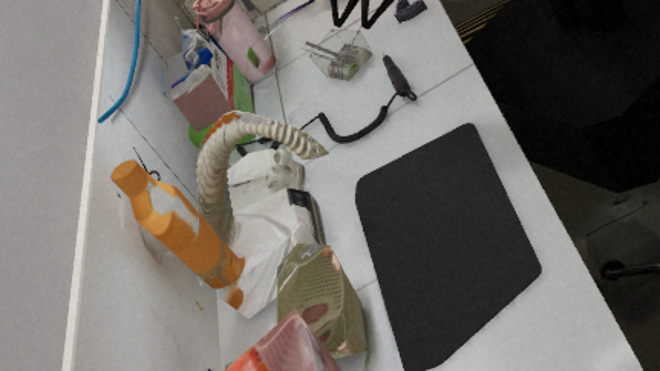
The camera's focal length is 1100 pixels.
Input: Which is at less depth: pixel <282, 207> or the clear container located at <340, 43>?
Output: Pixel <282, 207>.
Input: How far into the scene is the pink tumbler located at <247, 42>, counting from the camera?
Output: ~252 cm.
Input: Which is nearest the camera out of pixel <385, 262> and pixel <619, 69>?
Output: Pixel <385, 262>.
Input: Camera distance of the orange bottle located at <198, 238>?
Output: ~185 cm.
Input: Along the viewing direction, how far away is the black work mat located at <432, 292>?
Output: ~175 cm.
